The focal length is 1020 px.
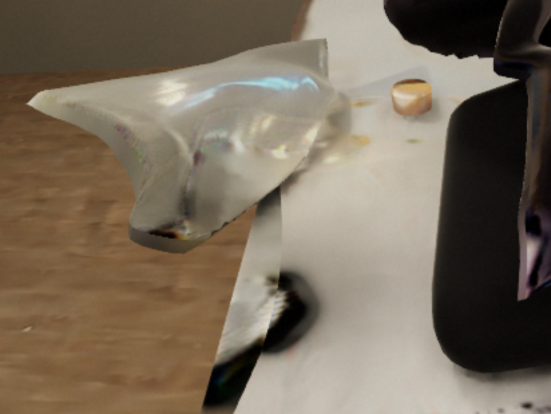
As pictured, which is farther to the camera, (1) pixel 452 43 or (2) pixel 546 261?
(1) pixel 452 43

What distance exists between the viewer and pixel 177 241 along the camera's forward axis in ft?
1.191

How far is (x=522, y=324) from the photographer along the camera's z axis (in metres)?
0.281

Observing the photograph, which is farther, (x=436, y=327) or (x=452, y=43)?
(x=452, y=43)

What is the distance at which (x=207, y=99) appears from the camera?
390mm

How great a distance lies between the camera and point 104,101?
405 mm

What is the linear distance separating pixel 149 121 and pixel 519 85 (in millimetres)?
138

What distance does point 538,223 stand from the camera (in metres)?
0.251

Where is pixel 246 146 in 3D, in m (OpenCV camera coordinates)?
(-0.011, -0.023, 0.388)

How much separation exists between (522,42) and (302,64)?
0.173 meters

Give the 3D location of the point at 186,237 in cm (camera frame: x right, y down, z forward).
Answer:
(-3.2, 1.1, 36.2)

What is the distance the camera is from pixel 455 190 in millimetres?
328

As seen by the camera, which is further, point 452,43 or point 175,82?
point 175,82

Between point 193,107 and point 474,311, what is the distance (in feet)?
0.496

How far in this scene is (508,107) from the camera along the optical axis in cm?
36.4

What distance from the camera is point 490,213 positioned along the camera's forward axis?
1.026 ft

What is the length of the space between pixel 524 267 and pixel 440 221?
0.070 meters
